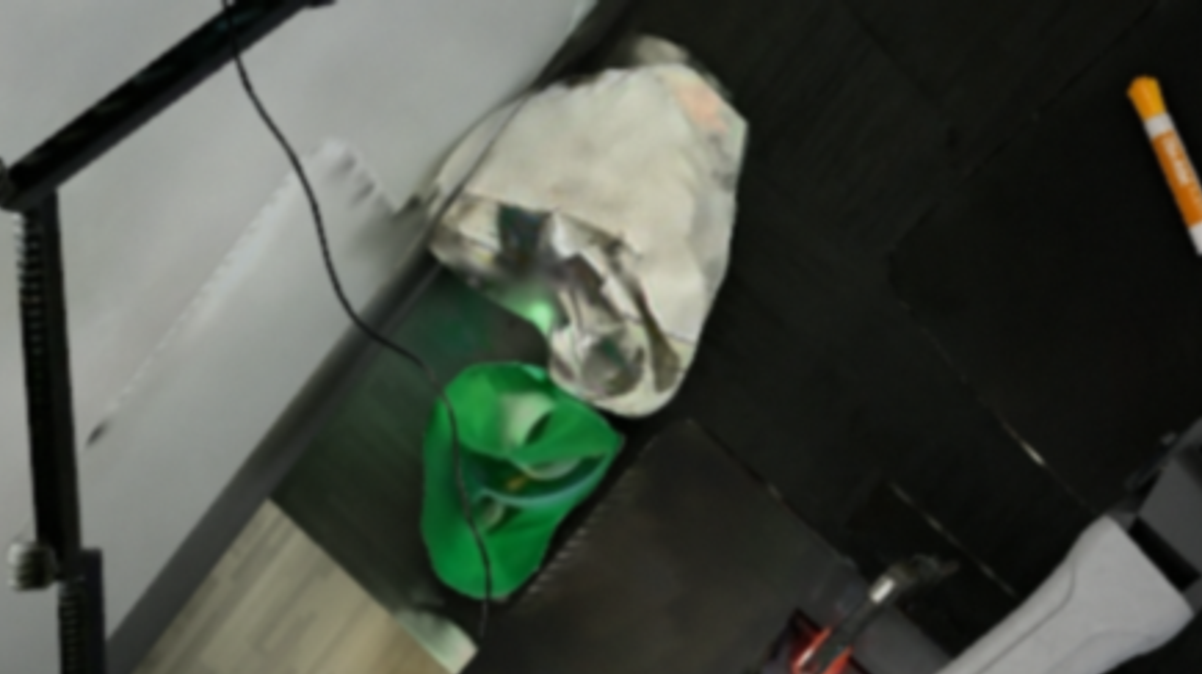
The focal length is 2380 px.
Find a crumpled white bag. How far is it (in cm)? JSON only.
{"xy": [592, 208], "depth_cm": 257.7}
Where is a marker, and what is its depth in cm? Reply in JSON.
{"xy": [1175, 167], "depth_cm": 152.2}
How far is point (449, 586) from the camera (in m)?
2.77
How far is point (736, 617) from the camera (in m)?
1.66
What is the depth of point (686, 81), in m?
2.57
